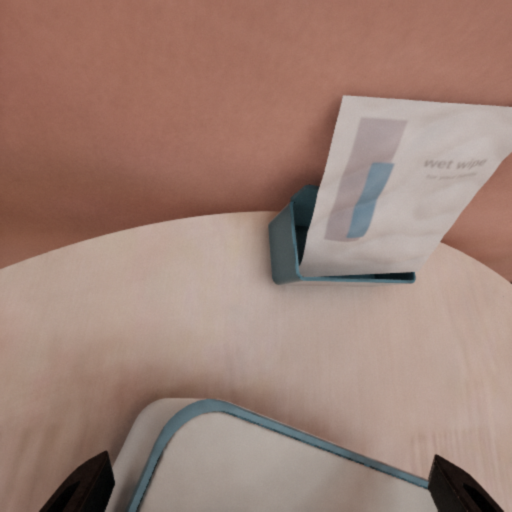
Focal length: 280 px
Estimate the straight-line distance from the gripper tips to the spot at column 324, row 47.
Answer:
14.6 cm
find the forward offset of the white packet at pixel column 392, row 164 from the fingertips along the tool axis
Answer:
8.6 cm
I want to know the distance between the gripper fingertips and the spot at column 373, row 355.
Answer:
16.6 cm
If the end effector should aim straight at the white packet at pixel column 392, row 164, what in-plane move is needed?
Answer:
6.4 cm to the right / 9.3 cm up
Is the spot at column 503, row 14 leftwards compared to the claw? Answer yes or no.
Answer:
no
